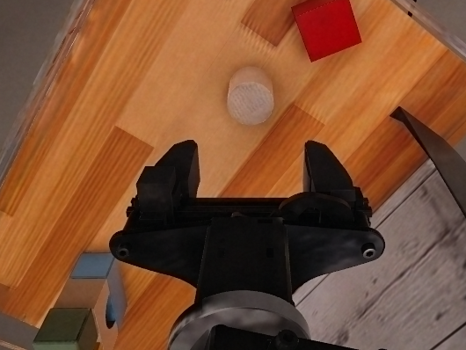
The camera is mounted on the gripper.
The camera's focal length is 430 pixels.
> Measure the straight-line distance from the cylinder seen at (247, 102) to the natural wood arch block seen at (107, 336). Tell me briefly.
About 21.6 centimetres.
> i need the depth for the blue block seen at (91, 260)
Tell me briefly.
Looks like 34.5 centimetres.
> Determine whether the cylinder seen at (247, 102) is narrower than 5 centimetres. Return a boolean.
true
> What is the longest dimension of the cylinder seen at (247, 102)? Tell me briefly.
3.9 centimetres, roughly.
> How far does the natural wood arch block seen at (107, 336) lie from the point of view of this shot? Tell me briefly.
Roughly 33.1 centimetres from the viewpoint.
